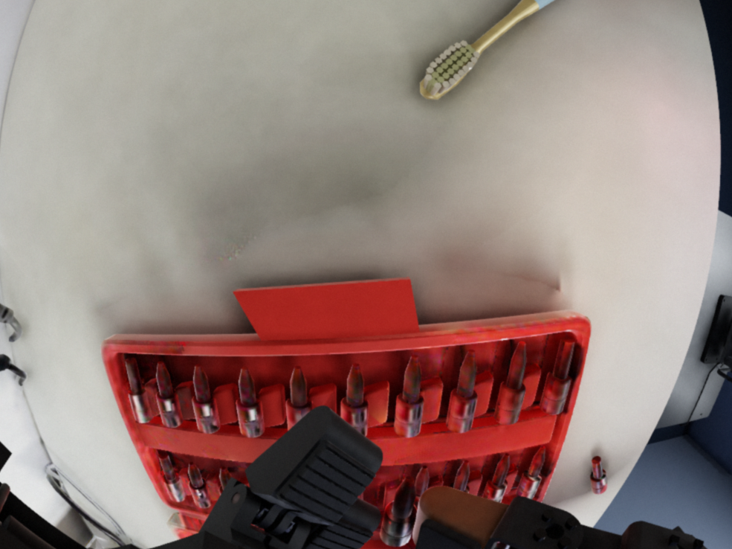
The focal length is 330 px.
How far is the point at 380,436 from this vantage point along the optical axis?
141mm

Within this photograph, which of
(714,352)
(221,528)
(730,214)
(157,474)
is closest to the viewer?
(221,528)

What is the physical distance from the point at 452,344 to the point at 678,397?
2.864 ft

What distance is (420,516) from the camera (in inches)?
3.54

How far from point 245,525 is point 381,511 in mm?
127

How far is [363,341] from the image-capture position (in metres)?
0.126

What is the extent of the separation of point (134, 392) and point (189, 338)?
0.175ft

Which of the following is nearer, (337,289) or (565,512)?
(565,512)

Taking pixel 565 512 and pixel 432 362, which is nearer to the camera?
pixel 565 512

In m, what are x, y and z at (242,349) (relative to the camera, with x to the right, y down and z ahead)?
(-0.051, 0.031, 0.129)

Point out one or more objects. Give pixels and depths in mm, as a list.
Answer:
- bit socket (500, 485): 144 mm

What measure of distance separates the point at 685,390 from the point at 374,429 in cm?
89.0

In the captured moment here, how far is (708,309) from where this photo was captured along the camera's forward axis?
1.557 ft

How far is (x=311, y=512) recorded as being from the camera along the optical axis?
7.1cm

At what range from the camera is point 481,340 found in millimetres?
125

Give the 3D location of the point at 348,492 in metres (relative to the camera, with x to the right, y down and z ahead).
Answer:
(-0.005, 0.058, 0.077)

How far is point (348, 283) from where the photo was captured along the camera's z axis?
0.124m

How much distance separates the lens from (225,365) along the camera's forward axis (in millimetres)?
144
